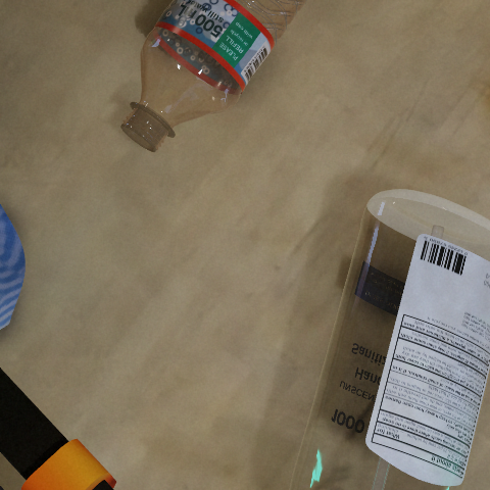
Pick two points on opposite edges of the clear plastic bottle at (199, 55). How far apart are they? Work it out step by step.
Actual span ≈ 6.3 cm
Opposite edges: (155, 25), (244, 87)
Span in pixels = √((244 − 155)² + (87 − 25)²) = 108 px
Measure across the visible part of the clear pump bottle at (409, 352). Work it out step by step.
Actual span ≈ 9.1 cm
Opposite edges: (331, 334), (489, 372)
Span in pixels = √((489 − 331)² + (372 − 334)²) = 163 px
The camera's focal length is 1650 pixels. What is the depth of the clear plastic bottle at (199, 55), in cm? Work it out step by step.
Depth = focal length × actual span ÷ span in pixels = 1650 × 6.3 ÷ 108 = 96.2 cm
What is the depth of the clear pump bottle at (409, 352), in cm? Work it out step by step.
Depth = focal length × actual span ÷ span in pixels = 1650 × 9.1 ÷ 163 = 92.1 cm
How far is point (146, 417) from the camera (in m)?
0.94
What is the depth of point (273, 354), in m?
0.95
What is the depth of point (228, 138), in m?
0.99
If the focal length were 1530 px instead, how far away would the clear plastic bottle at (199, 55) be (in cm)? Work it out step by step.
Depth = focal length × actual span ÷ span in pixels = 1530 × 6.3 ÷ 108 = 89.2 cm
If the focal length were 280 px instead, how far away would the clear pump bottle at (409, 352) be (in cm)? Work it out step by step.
Depth = focal length × actual span ÷ span in pixels = 280 × 9.1 ÷ 163 = 15.6 cm
